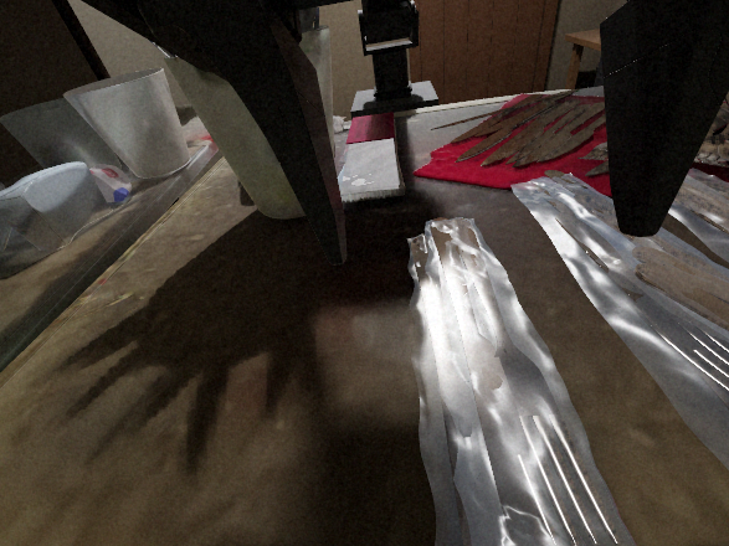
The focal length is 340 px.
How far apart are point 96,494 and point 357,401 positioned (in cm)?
10.7

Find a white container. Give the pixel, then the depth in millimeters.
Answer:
(55, 204), 577 millimeters

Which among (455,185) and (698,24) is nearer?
(698,24)

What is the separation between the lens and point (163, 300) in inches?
8.85

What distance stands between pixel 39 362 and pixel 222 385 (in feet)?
0.40

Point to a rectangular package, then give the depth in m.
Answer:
(369, 159), 0.319 m

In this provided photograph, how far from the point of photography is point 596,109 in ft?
1.14

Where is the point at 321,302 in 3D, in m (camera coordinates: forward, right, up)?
(0.201, -0.026, -0.016)

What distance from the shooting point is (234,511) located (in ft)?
0.42

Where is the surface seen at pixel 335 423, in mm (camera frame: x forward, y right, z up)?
(146, -12, -62)

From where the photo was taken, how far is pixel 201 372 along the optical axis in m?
0.18

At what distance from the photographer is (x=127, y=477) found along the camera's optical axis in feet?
0.47

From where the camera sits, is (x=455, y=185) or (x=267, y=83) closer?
(x=267, y=83)

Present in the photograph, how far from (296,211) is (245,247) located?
0.05 metres

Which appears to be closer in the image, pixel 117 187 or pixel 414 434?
pixel 414 434

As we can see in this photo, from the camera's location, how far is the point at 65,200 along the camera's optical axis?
0.59 metres

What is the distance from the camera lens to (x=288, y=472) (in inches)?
5.30

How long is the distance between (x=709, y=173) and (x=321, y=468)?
12.50 inches

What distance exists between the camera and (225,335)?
19.3 centimetres
